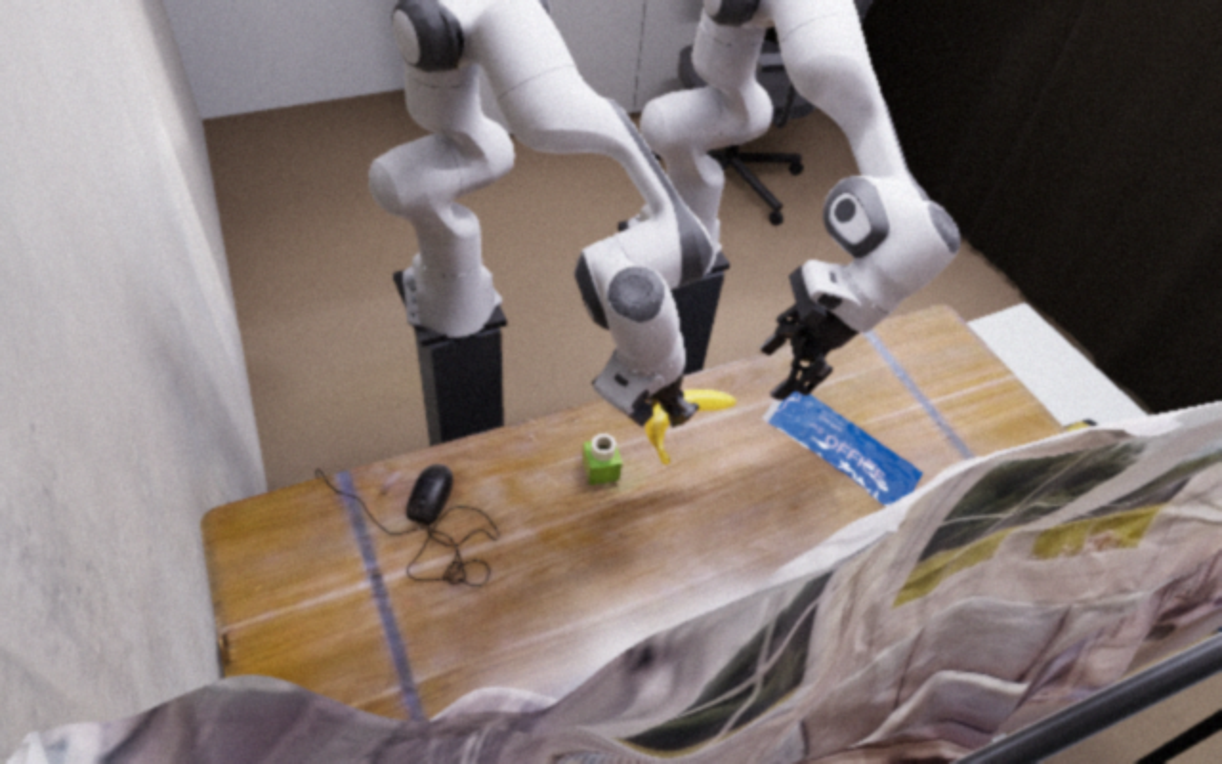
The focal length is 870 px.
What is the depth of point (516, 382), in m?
2.744
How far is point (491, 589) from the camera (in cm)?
132.3
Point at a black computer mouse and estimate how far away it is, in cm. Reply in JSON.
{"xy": [432, 499], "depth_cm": 138.7}
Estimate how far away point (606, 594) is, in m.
1.331
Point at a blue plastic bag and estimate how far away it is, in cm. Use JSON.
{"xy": [837, 434], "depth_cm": 156.7}
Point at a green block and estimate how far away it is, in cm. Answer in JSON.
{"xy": [600, 474], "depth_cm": 144.3}
